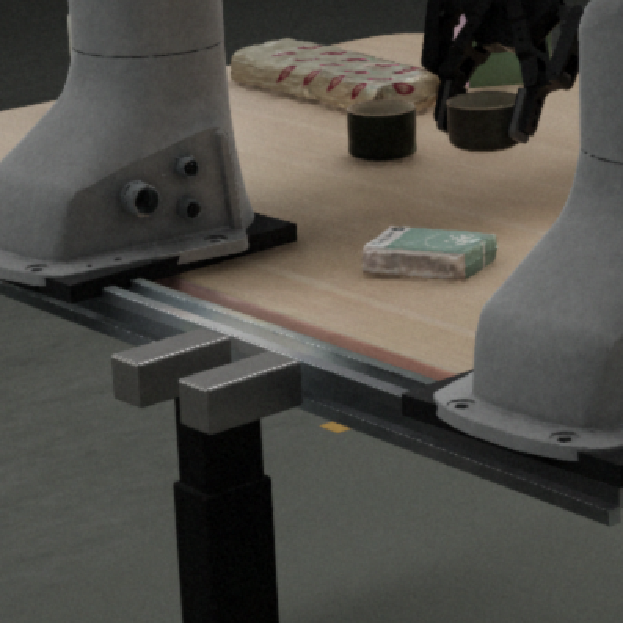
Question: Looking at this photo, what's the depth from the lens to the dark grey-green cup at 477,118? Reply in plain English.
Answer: The distance from the camera to the dark grey-green cup at 477,118 comes out to 1.79 m.

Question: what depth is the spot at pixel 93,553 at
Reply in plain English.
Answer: The z-distance from the camera to the spot at pixel 93,553 is 3.03 m.

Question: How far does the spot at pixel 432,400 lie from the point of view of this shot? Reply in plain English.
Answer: The distance between the lens and the spot at pixel 432,400 is 1.39 m.

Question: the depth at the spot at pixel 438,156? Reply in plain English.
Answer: The spot at pixel 438,156 has a depth from the camera of 2.01 m.

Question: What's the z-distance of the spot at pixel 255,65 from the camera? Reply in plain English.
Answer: From the viewpoint of this photo, the spot at pixel 255,65 is 2.28 m away.

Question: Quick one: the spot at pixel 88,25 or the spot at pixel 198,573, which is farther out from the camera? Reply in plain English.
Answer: Between the spot at pixel 198,573 and the spot at pixel 88,25, the greater distance from the camera belongs to the spot at pixel 198,573.

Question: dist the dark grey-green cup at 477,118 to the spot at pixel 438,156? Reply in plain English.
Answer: Straight-line distance, the dark grey-green cup at 477,118 to the spot at pixel 438,156: 0.22 m.

